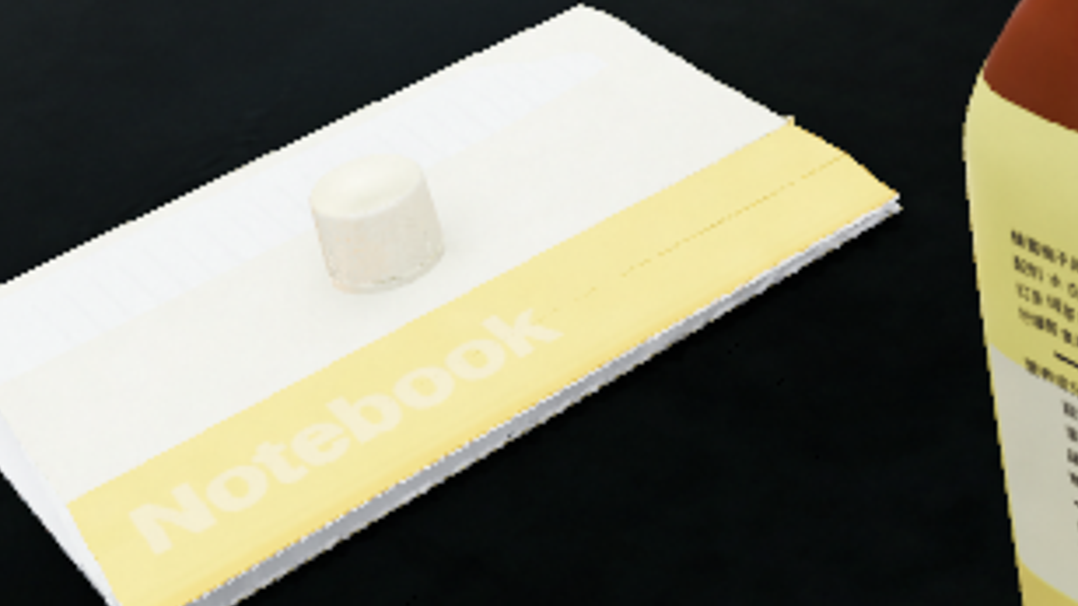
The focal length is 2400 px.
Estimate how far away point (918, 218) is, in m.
0.615
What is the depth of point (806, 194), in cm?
61.7
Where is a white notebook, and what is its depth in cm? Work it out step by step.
Position in the image: (246, 376)
Edge pixels: (24, 497), (720, 84)
Size in the image = √((720 - 24)² + (497 - 84)²) = 809 px
Physical size ≈ 21.2 cm
Distance from the camera = focal length · physical size / size in the image = 2400 · 21.2 / 809 = 62.9 cm
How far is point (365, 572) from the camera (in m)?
0.532
